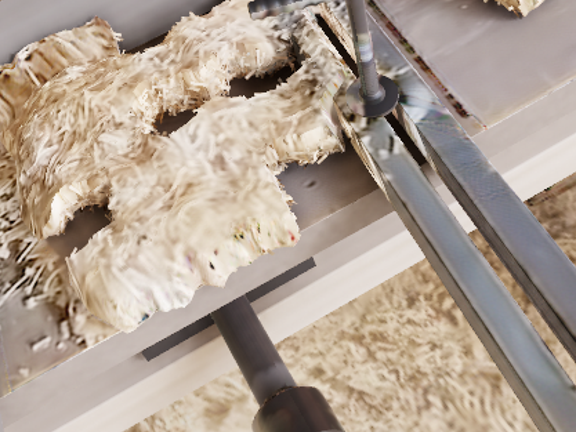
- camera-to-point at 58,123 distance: 621 millimeters.
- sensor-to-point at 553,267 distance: 483 millimeters.
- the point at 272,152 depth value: 574 millimeters.
